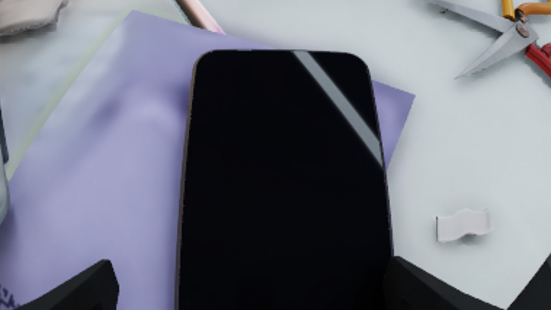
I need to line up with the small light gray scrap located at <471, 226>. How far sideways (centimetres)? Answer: 9.3 cm right
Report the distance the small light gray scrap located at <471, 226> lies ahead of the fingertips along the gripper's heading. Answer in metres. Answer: 0.017 m
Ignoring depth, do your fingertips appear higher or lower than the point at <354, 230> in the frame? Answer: lower
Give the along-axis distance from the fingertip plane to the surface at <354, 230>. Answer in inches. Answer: 0.5 in
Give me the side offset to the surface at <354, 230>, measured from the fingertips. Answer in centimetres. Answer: 3.7 cm right
